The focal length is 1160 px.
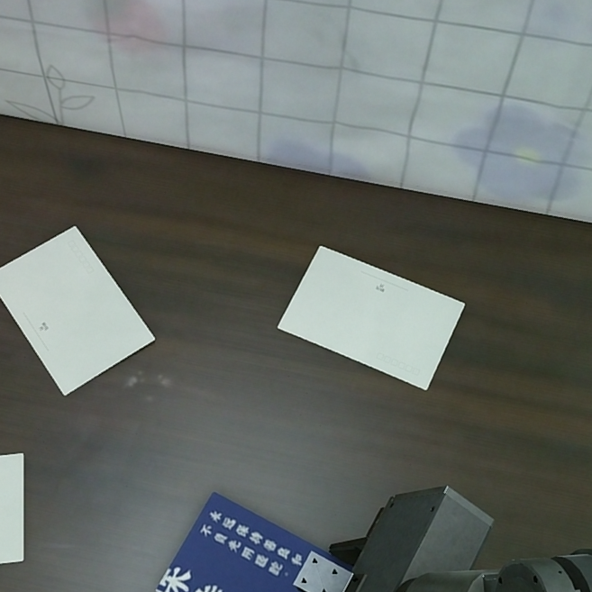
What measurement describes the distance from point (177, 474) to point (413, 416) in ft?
0.676

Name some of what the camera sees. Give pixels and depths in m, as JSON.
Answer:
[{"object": "white postcard", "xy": [84, 315], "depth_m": 1.041}]

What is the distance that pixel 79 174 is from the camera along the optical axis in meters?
1.116

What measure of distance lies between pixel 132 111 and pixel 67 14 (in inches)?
4.83

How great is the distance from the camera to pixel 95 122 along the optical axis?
1132 mm

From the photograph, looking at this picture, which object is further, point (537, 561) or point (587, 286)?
point (587, 286)

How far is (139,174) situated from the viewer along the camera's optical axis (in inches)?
43.91

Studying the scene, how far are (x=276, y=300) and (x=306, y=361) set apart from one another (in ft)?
0.219

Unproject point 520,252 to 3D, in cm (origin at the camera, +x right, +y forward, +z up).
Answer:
(20.6, 107.0, 4.0)

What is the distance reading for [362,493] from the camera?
96.3 centimetres

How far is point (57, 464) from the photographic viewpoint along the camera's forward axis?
38.53 inches

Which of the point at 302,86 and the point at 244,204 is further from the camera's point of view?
the point at 244,204

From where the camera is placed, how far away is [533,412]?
99.6 cm

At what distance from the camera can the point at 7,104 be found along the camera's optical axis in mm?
1138

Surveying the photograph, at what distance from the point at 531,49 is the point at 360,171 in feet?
0.749

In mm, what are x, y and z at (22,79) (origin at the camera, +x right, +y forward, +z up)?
(-258, 1100, 203)

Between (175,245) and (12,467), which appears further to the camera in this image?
(175,245)

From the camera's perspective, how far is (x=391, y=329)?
40.61 inches
